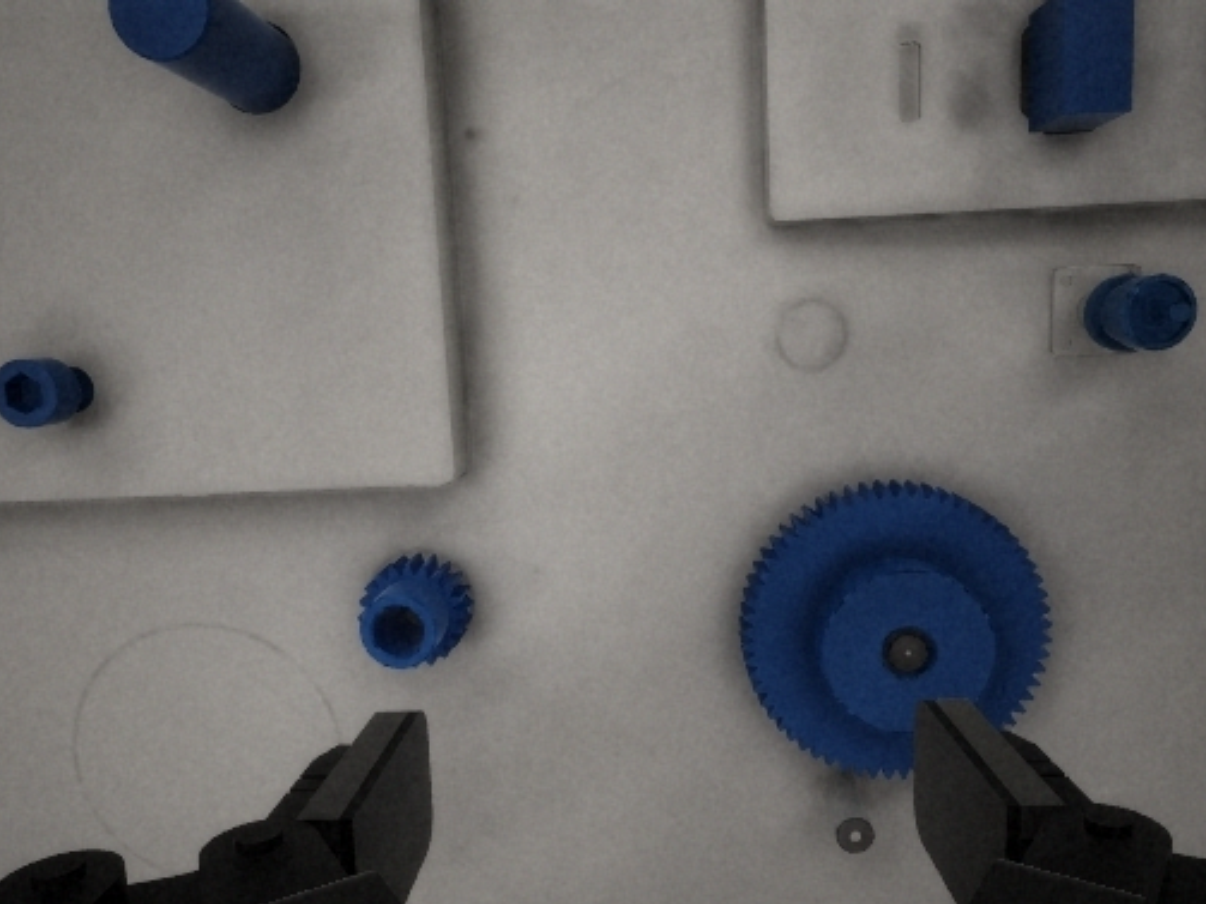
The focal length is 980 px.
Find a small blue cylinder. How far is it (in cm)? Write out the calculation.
Location: (44, 389)
Edges: (41, 357), (41, 426)
Span in pixels = 426 - 357 = 69 px
Real span: about 1.3 cm
Depth = focal length * real span / span in pixels = 980 * 1.3 / 69 = 18.5 cm
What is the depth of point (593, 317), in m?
0.20
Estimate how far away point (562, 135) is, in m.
0.20
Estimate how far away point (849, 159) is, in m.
0.19
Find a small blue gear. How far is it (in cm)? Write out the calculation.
Location: (413, 646)
Edges: (376, 659), (450, 567)
Span in pixels = sqrt((450 - 376)^2 + (659 - 567)^2) = 118 px
Real span: about 2.6 cm
Depth = focal length * real span / span in pixels = 980 * 2.6 / 118 = 21.6 cm
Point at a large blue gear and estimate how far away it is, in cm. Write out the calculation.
Location: (854, 603)
Edges: (753, 690), (1028, 556)
Span in pixels = sqrt((1028 - 753)^2 + (690 - 556)^2) = 306 px
Real span: about 6.2 cm
Depth = focal length * real span / span in pixels = 980 * 6.2 / 306 = 19.9 cm
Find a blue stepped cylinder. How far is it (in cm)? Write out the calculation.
Location: (1123, 322)
Edges: (1140, 276), (1140, 349)
Span in pixels = 349 - 276 = 73 px
Real span: about 1.3 cm
Depth = focal length * real span / span in pixels = 980 * 1.3 / 73 = 17.5 cm
